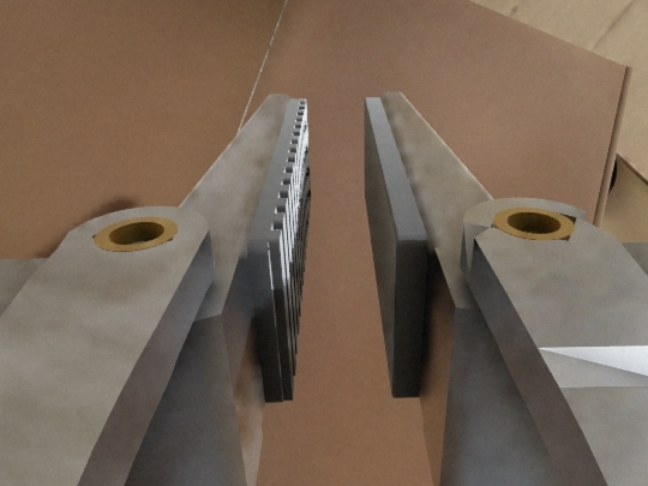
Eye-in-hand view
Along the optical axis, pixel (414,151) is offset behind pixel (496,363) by 3.2 cm.
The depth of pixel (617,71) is 17.6 cm.
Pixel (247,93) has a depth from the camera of 15.3 cm.
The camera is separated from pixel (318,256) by 15.0 cm.
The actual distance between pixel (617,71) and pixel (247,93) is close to 11.7 cm.
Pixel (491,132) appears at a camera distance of 16.5 cm.
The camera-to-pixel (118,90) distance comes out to 14.9 cm.
